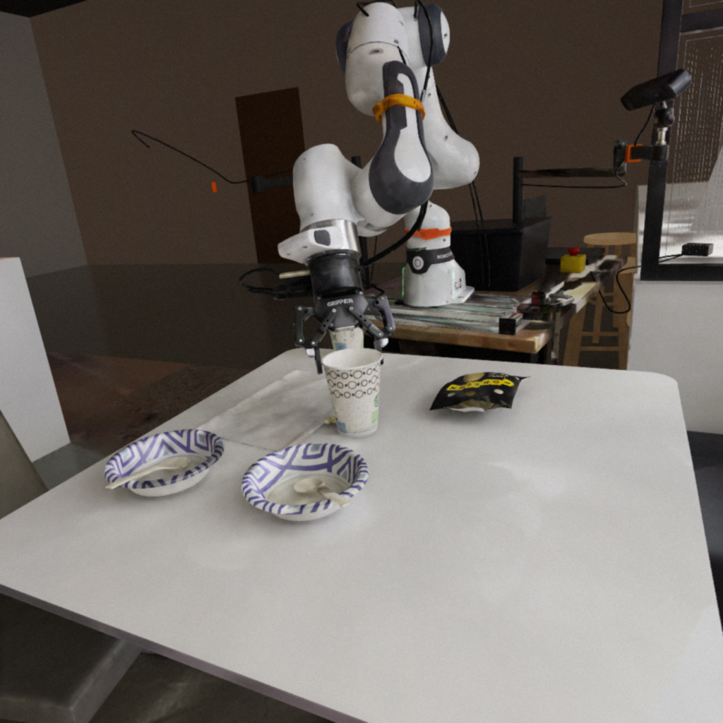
Determine the distance from the black packet at x=481, y=384 to the surface at x=354, y=407. -> 21 cm
Determine the distance from the paper cup at x=348, y=396 to the stop button at x=578, y=261. -> 139 cm
Determine the distance from the surface at x=373, y=174 to the spoon at x=315, y=484. -> 44 cm
Determine the distance from the surface at x=611, y=670 to the surface at x=45, y=507. -> 65 cm
Determine the distance from the surface at x=288, y=433 to the surface at x=540, y=361. -> 169 cm
I'd like the distance from the camera to the stop button at x=578, y=261. -> 188 cm
